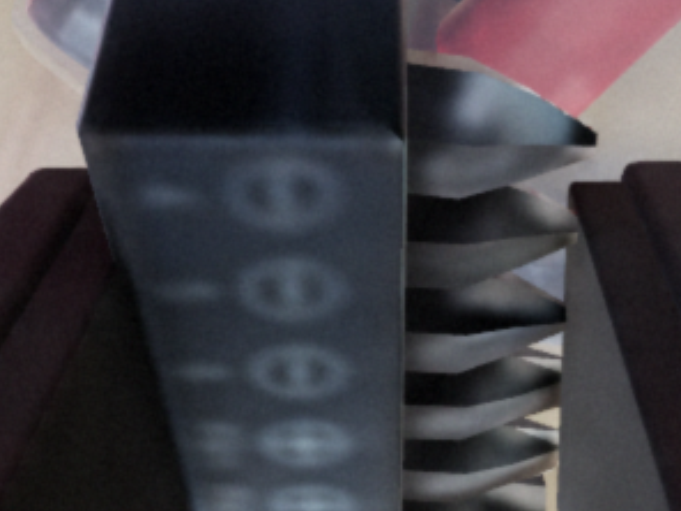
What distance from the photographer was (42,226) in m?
0.064

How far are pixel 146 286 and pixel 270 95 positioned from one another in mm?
13

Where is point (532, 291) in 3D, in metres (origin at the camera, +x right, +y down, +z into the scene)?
(0.011, 0.002, 0.070)

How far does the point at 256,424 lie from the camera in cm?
7.2

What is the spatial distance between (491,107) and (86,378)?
0.071 ft

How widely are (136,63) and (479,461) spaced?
0.120 feet

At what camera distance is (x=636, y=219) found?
2.50 inches

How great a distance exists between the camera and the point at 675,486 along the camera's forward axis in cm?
4.3

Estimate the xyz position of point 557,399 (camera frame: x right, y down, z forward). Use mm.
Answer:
(13, 9, 77)

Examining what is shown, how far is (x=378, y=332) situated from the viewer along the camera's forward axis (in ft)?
0.213

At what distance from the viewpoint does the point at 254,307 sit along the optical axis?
63 mm

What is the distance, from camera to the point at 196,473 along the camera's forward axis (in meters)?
0.076

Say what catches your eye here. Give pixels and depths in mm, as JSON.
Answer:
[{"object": "black screwdriver bit strip", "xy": [373, 341], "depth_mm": 65}]

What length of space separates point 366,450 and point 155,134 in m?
0.027

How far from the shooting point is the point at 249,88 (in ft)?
0.181
